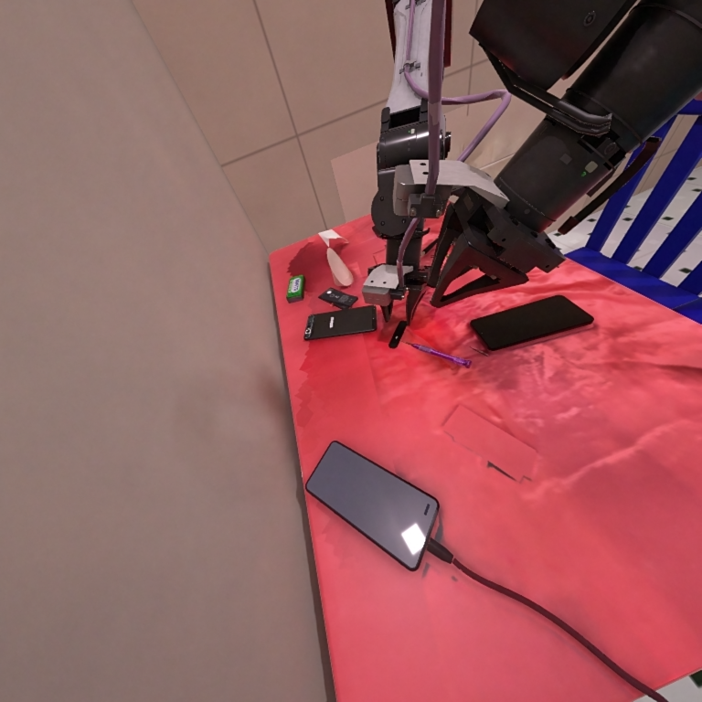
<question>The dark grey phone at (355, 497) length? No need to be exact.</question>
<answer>15 cm</answer>
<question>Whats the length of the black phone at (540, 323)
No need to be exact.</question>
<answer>16 cm</answer>
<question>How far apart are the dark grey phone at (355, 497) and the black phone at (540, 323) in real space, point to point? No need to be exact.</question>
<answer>38 cm</answer>
